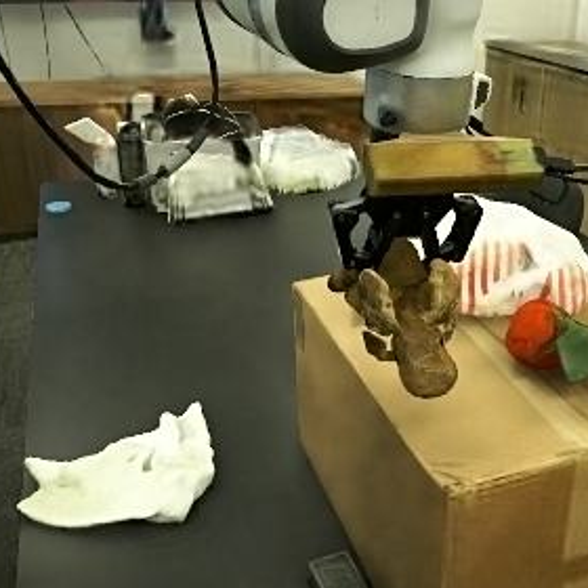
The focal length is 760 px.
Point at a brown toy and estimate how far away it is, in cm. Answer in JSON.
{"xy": [410, 303], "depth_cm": 67.1}
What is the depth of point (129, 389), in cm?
125.2
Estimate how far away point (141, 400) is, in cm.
122.6
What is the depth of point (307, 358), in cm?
101.1
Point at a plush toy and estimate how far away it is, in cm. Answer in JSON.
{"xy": [540, 339], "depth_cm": 79.1}
